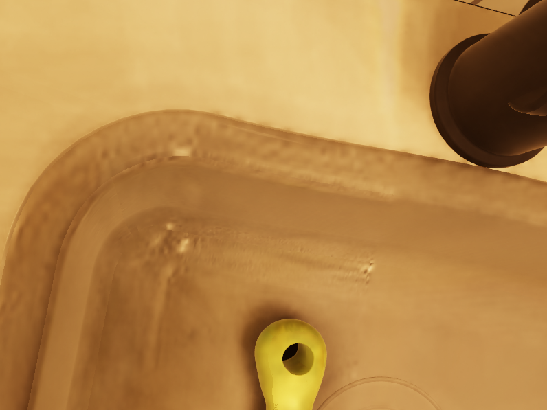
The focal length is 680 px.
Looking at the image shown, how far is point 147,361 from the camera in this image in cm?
22.1

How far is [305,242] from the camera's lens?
22.7 cm

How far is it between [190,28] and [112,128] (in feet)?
0.111

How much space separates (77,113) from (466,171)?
9.9 centimetres

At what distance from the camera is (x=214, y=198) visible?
192mm

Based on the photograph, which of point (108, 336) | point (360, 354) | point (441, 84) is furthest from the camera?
point (360, 354)

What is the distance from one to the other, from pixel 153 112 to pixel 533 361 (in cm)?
17.5

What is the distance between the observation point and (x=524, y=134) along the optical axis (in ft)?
0.527

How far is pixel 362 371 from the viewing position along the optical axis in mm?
238

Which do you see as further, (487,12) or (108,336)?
(108,336)

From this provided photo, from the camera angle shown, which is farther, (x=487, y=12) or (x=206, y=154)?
(x=487, y=12)

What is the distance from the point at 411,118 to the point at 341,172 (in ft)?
0.092

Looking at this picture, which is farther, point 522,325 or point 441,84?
point 522,325

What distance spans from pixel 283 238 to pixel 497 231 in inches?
2.69

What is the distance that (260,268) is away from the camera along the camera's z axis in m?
0.231

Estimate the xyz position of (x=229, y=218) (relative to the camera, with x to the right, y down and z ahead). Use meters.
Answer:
(-0.014, 0.004, 0.214)

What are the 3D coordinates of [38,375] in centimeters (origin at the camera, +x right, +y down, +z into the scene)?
(-5.2, 3.8, 14.9)

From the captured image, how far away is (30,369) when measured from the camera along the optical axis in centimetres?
14.8

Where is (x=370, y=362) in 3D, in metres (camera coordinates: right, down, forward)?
(0.034, 0.055, 0.239)

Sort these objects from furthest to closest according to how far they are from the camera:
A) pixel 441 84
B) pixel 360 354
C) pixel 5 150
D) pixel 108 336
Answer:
pixel 360 354
pixel 108 336
pixel 441 84
pixel 5 150

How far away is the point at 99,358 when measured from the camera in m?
0.212

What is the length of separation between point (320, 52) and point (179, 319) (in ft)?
0.332

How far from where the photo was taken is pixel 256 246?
0.745ft
